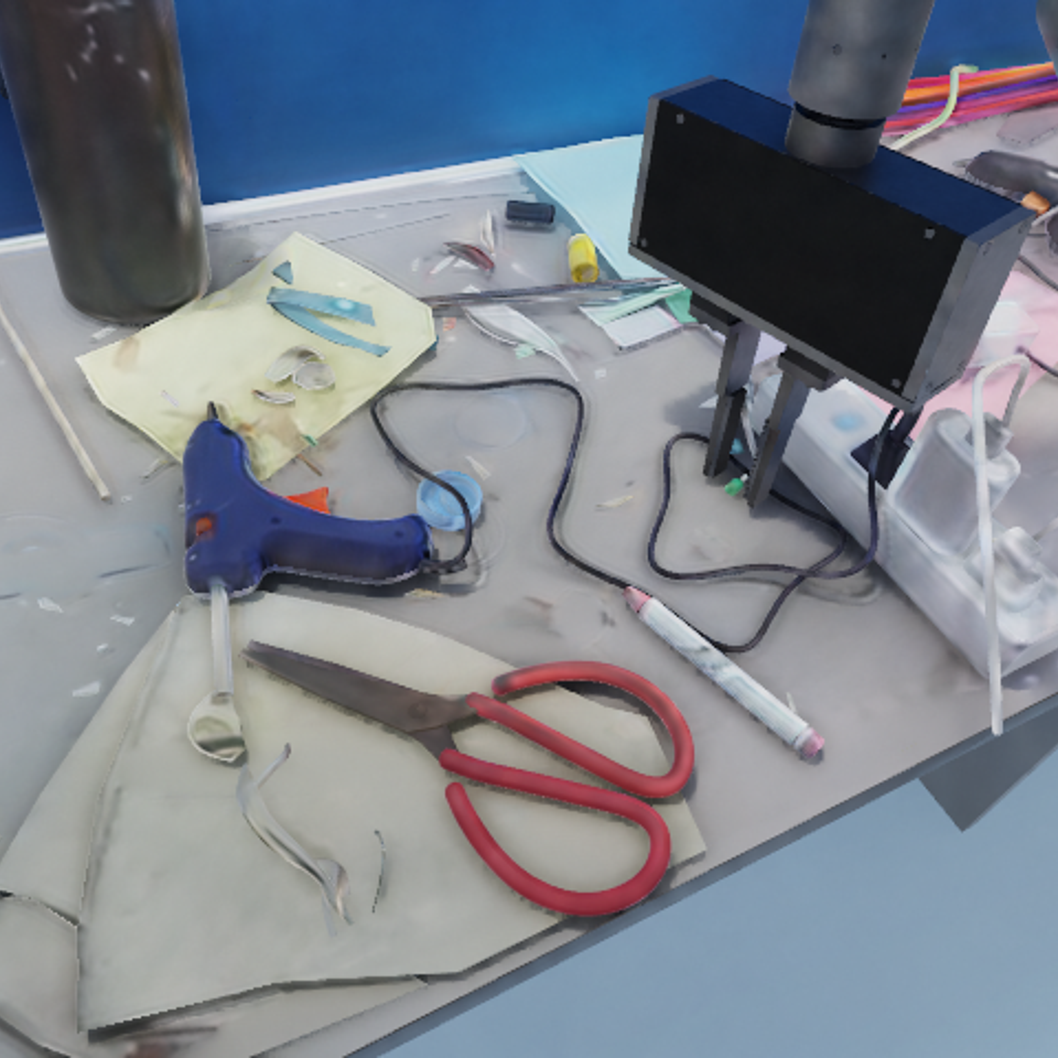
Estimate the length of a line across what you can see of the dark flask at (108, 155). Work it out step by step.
Physical size: about 8.4 cm
Endpoints: (26, 167), (193, 144)
Apparent size = sqrt((193 - 26)^2 + (167 - 144)^2) = 169 px
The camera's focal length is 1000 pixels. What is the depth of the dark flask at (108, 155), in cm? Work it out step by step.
Distance = focal length * physical size / apparent size = 1000 * 8.4 / 169 = 49.7 cm
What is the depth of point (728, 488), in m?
0.537
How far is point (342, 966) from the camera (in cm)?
35.4
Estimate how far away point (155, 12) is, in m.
0.467
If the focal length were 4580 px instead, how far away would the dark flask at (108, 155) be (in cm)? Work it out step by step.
Distance = focal length * physical size / apparent size = 4580 * 8.4 / 169 = 227.6 cm
